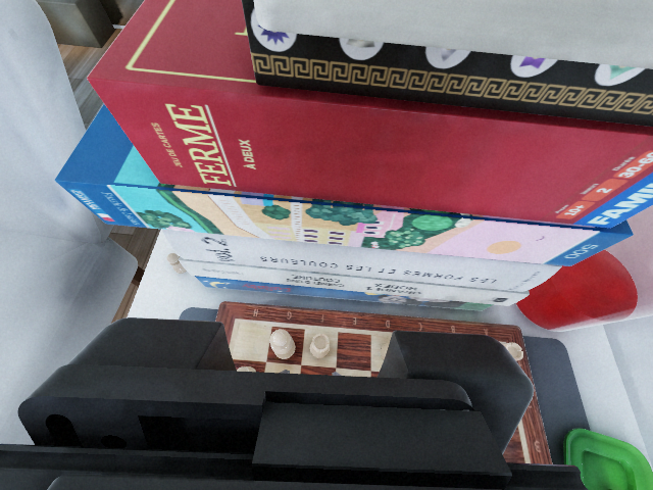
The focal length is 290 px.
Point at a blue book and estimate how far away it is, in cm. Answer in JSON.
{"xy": [421, 301], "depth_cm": 29.7}
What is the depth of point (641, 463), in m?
0.246
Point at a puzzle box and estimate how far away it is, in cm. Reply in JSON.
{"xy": [105, 177], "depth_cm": 17.1}
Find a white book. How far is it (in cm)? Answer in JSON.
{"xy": [308, 261], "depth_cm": 23.3}
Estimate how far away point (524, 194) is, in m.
0.151
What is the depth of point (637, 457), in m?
0.248
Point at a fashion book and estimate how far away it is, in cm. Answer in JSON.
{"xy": [486, 293], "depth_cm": 25.7}
